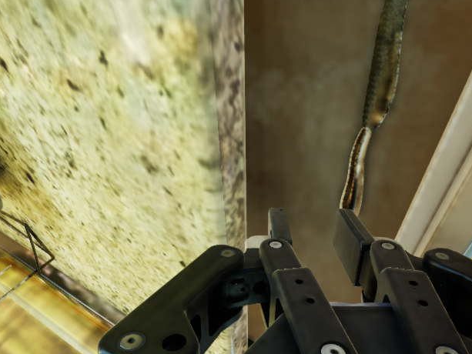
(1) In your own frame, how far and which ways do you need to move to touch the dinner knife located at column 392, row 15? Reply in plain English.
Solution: 6.8 centimeters right, 10.5 centimeters up and 10.8 centimeters forward to reach the dinner knife.
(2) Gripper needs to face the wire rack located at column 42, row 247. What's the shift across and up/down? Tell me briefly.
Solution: 28.8 centimeters left and 13.4 centimeters down, roughly.
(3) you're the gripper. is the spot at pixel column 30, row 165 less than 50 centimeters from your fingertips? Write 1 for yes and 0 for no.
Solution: 1
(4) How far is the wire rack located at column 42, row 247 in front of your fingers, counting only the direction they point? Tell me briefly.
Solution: It's 22.3 centimeters.
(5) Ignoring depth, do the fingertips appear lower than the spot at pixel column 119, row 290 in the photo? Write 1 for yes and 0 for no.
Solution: 0.
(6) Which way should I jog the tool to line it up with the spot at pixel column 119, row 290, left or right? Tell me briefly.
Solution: From what I can see, left.
